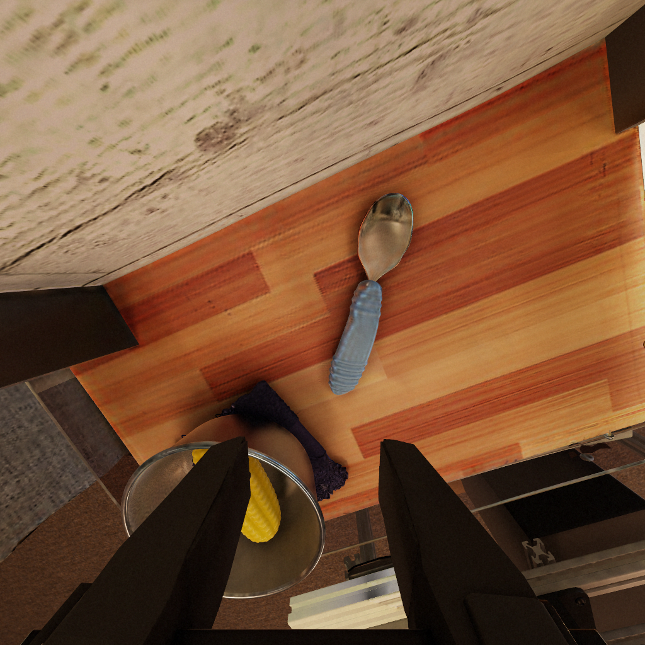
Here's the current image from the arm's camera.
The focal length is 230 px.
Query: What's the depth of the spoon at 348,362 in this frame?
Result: 6 in.
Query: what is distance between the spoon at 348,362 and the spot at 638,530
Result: 20 in.
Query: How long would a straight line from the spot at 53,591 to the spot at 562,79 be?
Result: 80 in.
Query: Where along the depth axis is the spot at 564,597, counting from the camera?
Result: 9 in.
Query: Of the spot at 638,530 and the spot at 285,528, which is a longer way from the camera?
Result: The spot at 638,530.
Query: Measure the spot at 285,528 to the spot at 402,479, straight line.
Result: 6 in.
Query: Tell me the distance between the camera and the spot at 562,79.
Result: 5 in.
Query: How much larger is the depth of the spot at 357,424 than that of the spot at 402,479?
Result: 4 in.
